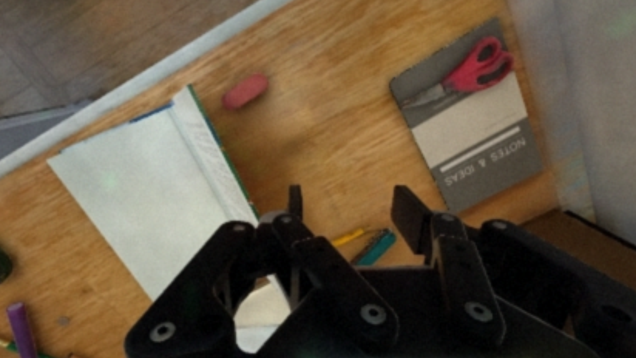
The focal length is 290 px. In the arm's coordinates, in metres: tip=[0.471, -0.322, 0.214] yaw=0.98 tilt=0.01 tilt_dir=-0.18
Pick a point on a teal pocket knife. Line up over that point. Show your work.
Teal pocket knife: at (372, 249)
Where the gripper would land: (315, 129)
Offset right in the picture ≈ 0.081 m
Offset up in the picture ≈ -0.161 m
Picture right, in the arm's axes = (cos(yaw), sin(yaw)) = (cos(0.98), sin(0.98)) = (0.557, 0.830)
Picture up, in the arm's axes = (-sin(yaw), cos(yaw)) = (-0.830, 0.557)
Move = offset right × picture right + offset up × picture up = 0.081 × (0.557, 0.830) + (-0.161) × (-0.830, 0.557) = (0.179, -0.022) m
New position = tip + move = (0.471, -0.322) + (0.179, -0.022) = (0.650, -0.344) m
Length of the move = √(0.179² + (-0.022)²) = 0.180 m
Already lined up (within 0.02 m)? 0.180 ≥ 0.02, so no
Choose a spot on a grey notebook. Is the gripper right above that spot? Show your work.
Grey notebook: at (473, 158)
Where the gripper would land: (315, 129)
Offset right in the picture ≈ 0.200 m
Offset up in the picture ≈ -0.034 m
Picture right, in the arm's axes = (cos(yaw), sin(yaw)) = (cos(0.98), sin(0.98)) = (0.557, 0.830)
Picture up, in the arm's axes = (-sin(yaw), cos(yaw)) = (-0.830, 0.557)
Move = offset right × picture right + offset up × picture up = 0.200 × (0.557, 0.830) + (-0.034) × (-0.830, 0.557) = (0.140, 0.147) m
New position = tip + move = (0.471, -0.322) + (0.140, 0.147) = (0.611, -0.175) m
Length of the move = √(0.140² + 0.147²) = 0.203 m
Lined up (within 0.02 m)? 0.203 ≥ 0.02, so no
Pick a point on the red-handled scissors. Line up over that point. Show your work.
Red-handled scissors: at (463, 70)
Where the gripper would land: (315, 129)
Offset right in the picture ≈ 0.160 m
Offset up in the picture ≈ 0.071 m
Picture right, in the arm's axes = (cos(yaw), sin(yaw)) = (cos(0.98), sin(0.98)) = (0.557, 0.830)
Picture up, in the arm's axes = (-sin(yaw), cos(yaw)) = (-0.830, 0.557)
Move = offset right × picture right + offset up × picture up = 0.160 × (0.557, 0.830) + 0.071 × (-0.830, 0.557) = (0.030, 0.172) m
New position = tip + move = (0.471, -0.322) + (0.030, 0.172) = (0.501, -0.150) m
Length of the move = √(0.030² + 0.172²) = 0.175 m
Already lined up (within 0.02 m)? 0.175 ≥ 0.02, so no
